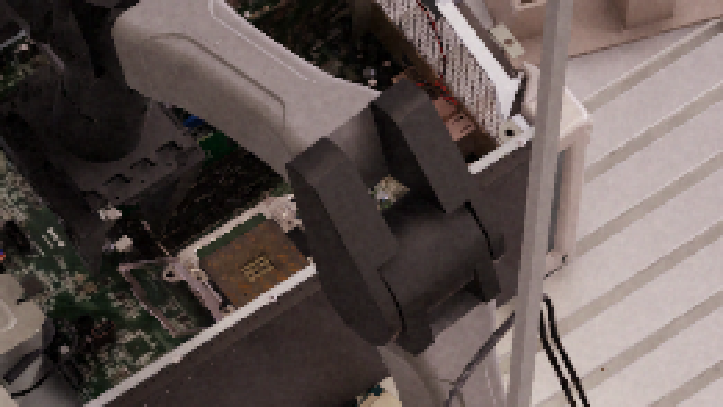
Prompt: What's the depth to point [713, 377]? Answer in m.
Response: ~4.43 m.

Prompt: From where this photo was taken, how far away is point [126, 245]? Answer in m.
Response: ~4.41 m.

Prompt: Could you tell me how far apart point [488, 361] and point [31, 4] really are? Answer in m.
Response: ~0.37 m.

